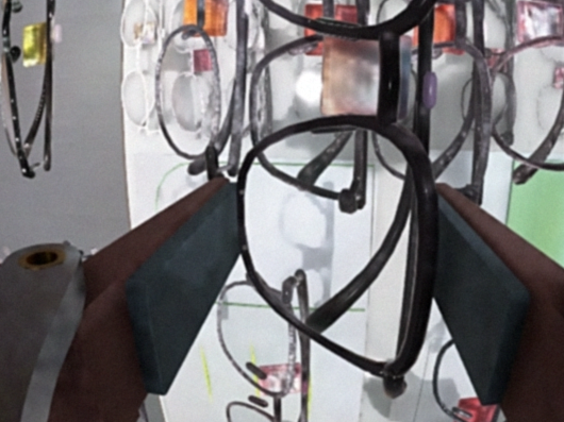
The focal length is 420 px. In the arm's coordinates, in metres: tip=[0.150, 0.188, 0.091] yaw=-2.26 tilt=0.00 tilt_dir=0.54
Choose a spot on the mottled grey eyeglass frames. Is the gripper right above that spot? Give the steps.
Mottled grey eyeglass frames: at (252, 353)
Going straight down, the gripper lands at: (330, 174)
Gap right in the picture ~ -0.034 m
Gap up in the picture ~ -0.088 m
Picture right, in the arm's axes = (cos(yaw), sin(yaw)) = (cos(-2.26), sin(-2.26)) = (-0.636, -0.772)
Picture up, in the arm's axes = (-sin(yaw), cos(yaw)) = (0.772, -0.636)
Move = gap right * picture right + gap up * picture up = -0.034 * (-0.636, -0.772) + (-0.088) * (0.772, -0.636) = (-0.046, 0.082) m
Goal = tip + move = (0.150, 0.188) + (-0.046, 0.082) = (0.104, 0.270) m
Length of the move = sqrt((-0.046)**2 + 0.082**2) = 0.094 m
Lined up (within 0.02 m)? 0.094 >= 0.02, so no
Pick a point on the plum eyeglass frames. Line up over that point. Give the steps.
Plum eyeglass frames: at (548, 72)
Going straight down, the gripper lands at: (330, 174)
Gap right in the picture ~ 0.090 m
Gap up in the picture ~ 0.045 m
Picture right, in the arm's axes = (cos(yaw), sin(yaw)) = (cos(-2.26), sin(-2.26)) = (-0.636, -0.772)
Picture up, in the arm's axes = (-sin(yaw), cos(yaw)) = (0.772, -0.636)
Move = gap right * picture right + gap up * picture up = 0.090 * (-0.636, -0.772) + 0.045 * (0.772, -0.636) = (-0.022, -0.098) m
Goal = tip + move = (0.150, 0.188) + (-0.022, -0.098) = (0.128, 0.090) m
Length of the move = sqrt((-0.022)**2 + (-0.098)**2) = 0.100 m
Lined up before moving (within 0.02 m)? 0.100 >= 0.02, so no
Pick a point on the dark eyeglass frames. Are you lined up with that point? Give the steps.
Dark eyeglass frames: at (188, 53)
Going straight down, the gripper lands at: (330, 174)
Gap right in the picture ~ -0.057 m
Gap up in the picture ~ 0.047 m
Picture right, in the arm's axes = (cos(yaw), sin(yaw)) = (cos(-2.26), sin(-2.26)) = (-0.636, -0.772)
Picture up, in the arm's axes = (-sin(yaw), cos(yaw)) = (0.772, -0.636)
Move = gap right * picture right + gap up * picture up = -0.057 * (-0.636, -0.772) + 0.047 * (0.772, -0.636) = (0.073, 0.014) m
Goal = tip + move = (0.150, 0.188) + (0.073, 0.014) = (0.223, 0.202) m
Length of the move = sqrt(0.073**2 + 0.014**2) = 0.074 m
Lined up (within 0.02 m)? 0.074 >= 0.02, so no
